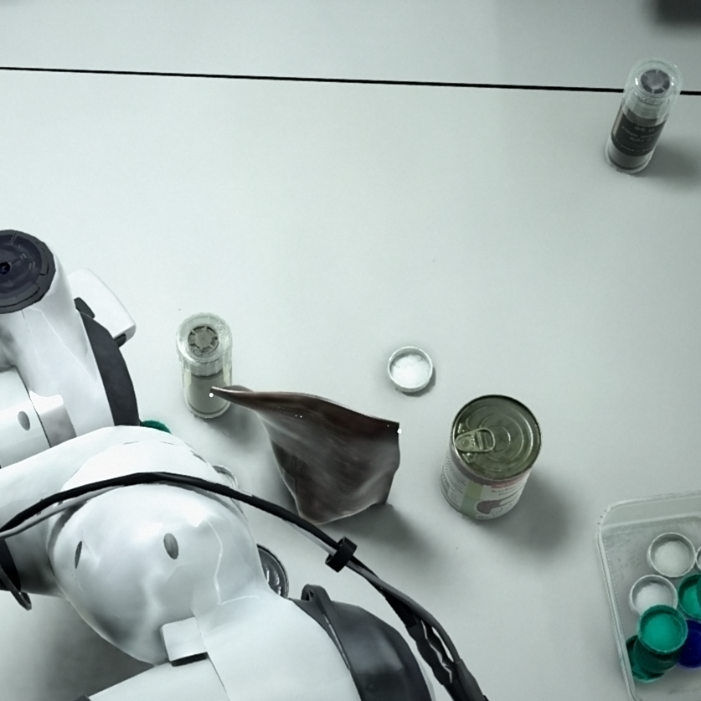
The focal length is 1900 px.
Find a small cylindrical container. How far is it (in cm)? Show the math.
Position in the image: (641, 95)
Edges: (619, 106), (664, 123)
Size in pixels = √((664 - 619)² + (123 - 106)²) = 48 px
True size ≈ 4.3 cm
Depth = focal length × true size / size in pixels = 1900 × 4.3 / 48 = 170.2 cm
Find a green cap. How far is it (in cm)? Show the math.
Position in the image: (656, 632)
Edges: (645, 610), (678, 648)
Size in pixels = √((678 - 645)² + (648 - 610)²) = 50 px
True size ≈ 4.0 cm
Depth = focal length × true size / size in pixels = 1900 × 4.0 / 50 = 152.0 cm
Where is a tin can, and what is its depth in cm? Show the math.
Position in the image: (478, 486)
Edges: (449, 438), (529, 475)
Size in pixels = √((529 - 449)² + (475 - 438)²) = 88 px
True size ≈ 7.5 cm
Depth = focal length × true size / size in pixels = 1900 × 7.5 / 88 = 161.9 cm
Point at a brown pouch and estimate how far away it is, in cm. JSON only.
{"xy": [327, 474], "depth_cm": 157.3}
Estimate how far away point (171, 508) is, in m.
0.976
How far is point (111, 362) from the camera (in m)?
1.297
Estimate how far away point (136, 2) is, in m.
1.848
